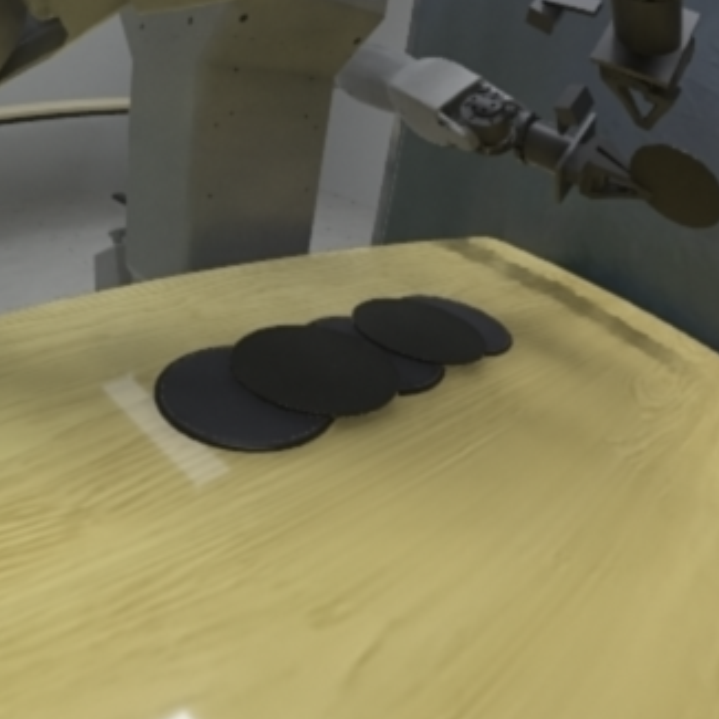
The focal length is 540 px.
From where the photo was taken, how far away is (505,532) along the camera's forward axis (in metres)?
0.267

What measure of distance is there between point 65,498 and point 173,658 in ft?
0.328

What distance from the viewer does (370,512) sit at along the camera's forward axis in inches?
10.26

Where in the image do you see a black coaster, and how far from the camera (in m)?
(399, 321), 0.447 m

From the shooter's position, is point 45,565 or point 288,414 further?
point 288,414

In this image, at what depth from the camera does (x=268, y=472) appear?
27.1 cm

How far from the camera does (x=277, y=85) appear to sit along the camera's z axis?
0.524m

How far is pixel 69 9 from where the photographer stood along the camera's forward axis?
19.5cm

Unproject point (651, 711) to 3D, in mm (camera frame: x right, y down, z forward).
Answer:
(137, 147, 182)

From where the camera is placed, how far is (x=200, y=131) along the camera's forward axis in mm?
486

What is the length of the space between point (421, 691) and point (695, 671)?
0.150 meters

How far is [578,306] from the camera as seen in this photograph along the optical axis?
0.637m

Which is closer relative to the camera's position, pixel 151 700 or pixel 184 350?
pixel 151 700

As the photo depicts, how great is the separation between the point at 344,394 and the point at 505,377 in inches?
6.07

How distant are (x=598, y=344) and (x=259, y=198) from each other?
1.294 ft

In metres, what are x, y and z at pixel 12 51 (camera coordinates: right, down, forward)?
(-0.172, -0.171, 0.214)

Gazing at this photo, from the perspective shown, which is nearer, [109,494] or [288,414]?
[109,494]

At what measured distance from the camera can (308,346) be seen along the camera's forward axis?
0.379 m
